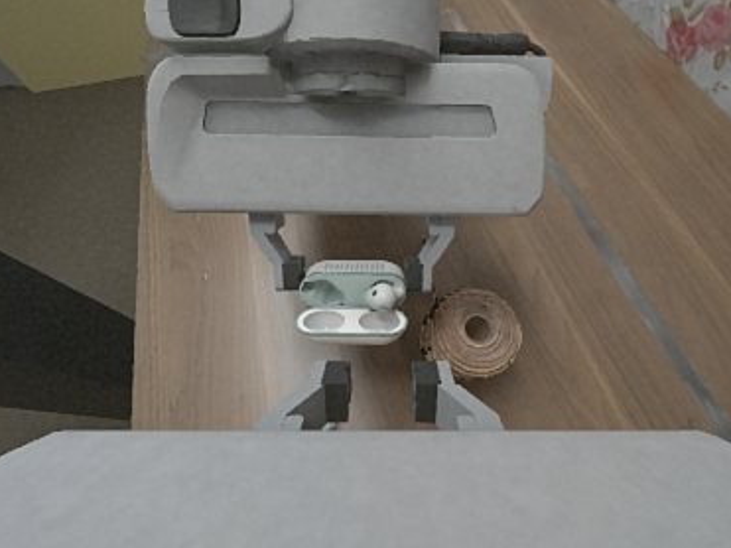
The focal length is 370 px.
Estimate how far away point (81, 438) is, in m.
0.100
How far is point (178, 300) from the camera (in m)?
0.351
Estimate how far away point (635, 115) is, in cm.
48.4
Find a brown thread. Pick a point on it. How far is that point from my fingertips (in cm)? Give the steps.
Where the fingertips would meet: pixel (381, 375), depth ≈ 15.6 cm
Brown thread: pixel (479, 330), depth ≈ 28.6 cm
Forward = object depth − fingertip depth = 28.6 − 15.6 = 13.0 cm
Right of the fingertips ≈ 7.4 cm
Down from the fingertips ≈ 1.1 cm
Straight-line distance = √(forward² + right² + down²) = √(13.0² + 7.4² + 1.1²) = 15.0 cm
